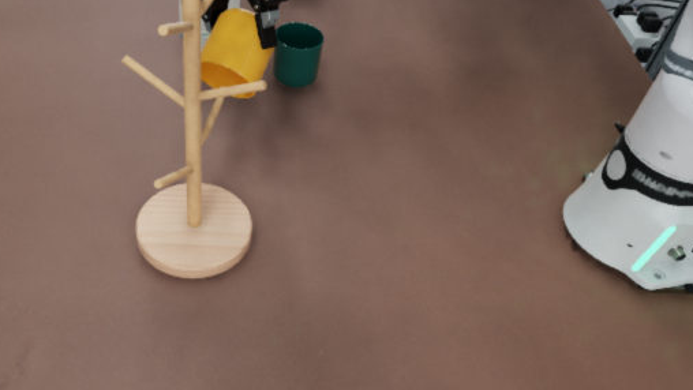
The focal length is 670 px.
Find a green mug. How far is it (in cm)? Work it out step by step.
Location: (295, 57)
Edges: (293, 88), (301, 23)
Apparent size = √((301 − 293)² + (88 − 23)²) = 65 px
Physical size ≈ 10.0 cm
Depth = focal length × physical size ÷ apparent size = 670 × 10.0 ÷ 65 = 103.1 cm
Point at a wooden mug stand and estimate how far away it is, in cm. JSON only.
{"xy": [171, 233], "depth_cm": 77.1}
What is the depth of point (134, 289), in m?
0.74
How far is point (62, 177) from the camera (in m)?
0.85
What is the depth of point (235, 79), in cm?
77.1
